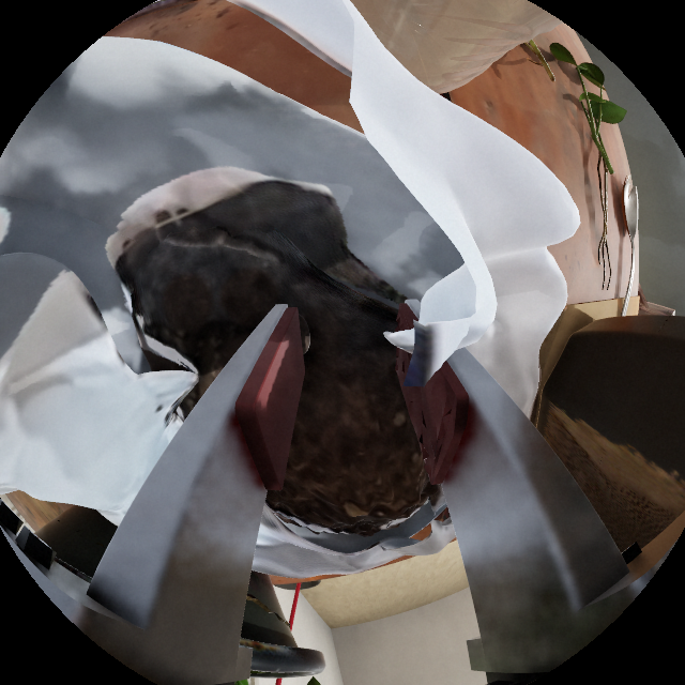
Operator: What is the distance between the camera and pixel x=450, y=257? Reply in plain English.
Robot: The camera is 85 mm from pixel x=450, y=257.
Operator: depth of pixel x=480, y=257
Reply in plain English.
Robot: Close to 17 mm.
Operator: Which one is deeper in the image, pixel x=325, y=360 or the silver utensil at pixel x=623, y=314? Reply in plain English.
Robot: Farther: the silver utensil at pixel x=623, y=314
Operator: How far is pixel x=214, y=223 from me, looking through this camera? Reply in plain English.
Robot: About 92 mm from the camera.
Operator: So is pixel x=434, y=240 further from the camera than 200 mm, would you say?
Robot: no
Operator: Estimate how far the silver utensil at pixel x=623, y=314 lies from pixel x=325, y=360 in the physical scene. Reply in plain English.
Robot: 289 mm
